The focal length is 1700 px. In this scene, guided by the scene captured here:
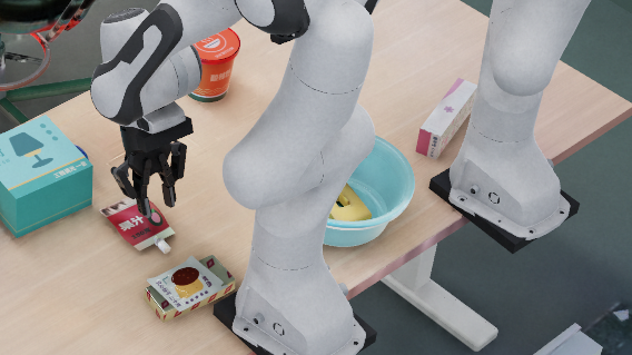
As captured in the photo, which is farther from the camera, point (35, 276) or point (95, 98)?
point (35, 276)

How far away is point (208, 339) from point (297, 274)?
0.647 feet

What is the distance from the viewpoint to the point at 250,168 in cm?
242.3

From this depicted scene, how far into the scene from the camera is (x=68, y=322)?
2693 millimetres

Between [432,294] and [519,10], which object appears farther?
[432,294]

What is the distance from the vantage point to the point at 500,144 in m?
2.885

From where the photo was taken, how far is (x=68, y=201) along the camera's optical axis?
2.844 meters

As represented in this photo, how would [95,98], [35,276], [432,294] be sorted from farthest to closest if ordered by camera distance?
[432,294], [35,276], [95,98]

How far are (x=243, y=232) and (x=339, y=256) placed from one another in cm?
17.0

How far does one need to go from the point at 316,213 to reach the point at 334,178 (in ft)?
0.223

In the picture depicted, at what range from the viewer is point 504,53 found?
2694mm

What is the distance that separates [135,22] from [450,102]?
729mm

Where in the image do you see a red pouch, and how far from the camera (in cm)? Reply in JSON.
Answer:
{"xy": [144, 235], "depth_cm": 283.4}

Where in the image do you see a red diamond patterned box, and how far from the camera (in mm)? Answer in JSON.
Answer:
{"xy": [155, 298], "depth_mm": 2716}

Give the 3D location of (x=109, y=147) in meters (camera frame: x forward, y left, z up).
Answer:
(3.003, 0.366, 0.053)

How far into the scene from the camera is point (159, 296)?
8.927 feet

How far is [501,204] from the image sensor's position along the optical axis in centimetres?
292.7

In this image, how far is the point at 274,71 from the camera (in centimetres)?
320.7

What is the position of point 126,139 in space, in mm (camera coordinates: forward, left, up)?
(2705, 303, 60)

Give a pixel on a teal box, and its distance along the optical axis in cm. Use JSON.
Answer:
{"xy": [75, 203], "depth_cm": 285.8}

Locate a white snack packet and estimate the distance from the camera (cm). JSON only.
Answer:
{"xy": [195, 278], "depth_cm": 274.4}
